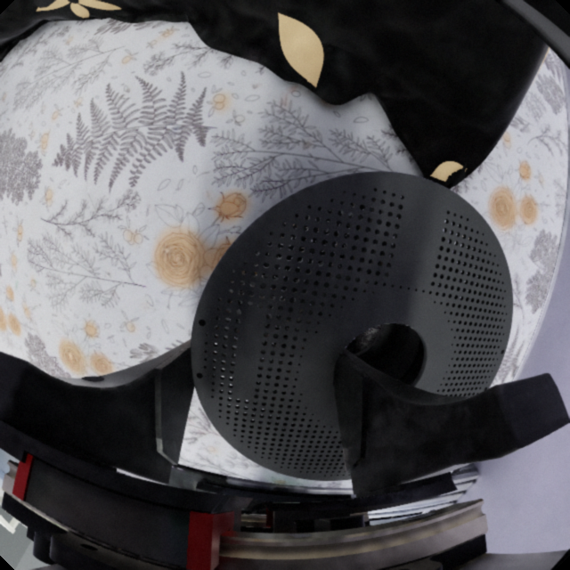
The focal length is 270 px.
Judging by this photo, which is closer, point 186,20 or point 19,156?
point 186,20

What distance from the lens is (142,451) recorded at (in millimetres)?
74

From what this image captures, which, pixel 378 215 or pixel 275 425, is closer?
pixel 378 215

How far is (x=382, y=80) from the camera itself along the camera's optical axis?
13.8 centimetres

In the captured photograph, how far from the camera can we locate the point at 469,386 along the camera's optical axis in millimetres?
144

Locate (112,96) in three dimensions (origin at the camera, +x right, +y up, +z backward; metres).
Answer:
(-0.145, 0.158, -0.156)

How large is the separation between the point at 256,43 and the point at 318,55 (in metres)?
0.05

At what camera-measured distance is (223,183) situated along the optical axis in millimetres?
179

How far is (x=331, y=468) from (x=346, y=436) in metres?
0.07

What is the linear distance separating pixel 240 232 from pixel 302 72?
125mm

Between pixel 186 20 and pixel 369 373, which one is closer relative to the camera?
pixel 369 373

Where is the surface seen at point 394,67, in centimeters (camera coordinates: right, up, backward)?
(7.0, 13.9, -12.3)

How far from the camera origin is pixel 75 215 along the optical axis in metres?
0.18

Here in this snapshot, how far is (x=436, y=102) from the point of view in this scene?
12.6 cm

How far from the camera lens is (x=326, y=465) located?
152 millimetres

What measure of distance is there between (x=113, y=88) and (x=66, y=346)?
251 millimetres

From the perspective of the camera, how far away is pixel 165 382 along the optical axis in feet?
0.31
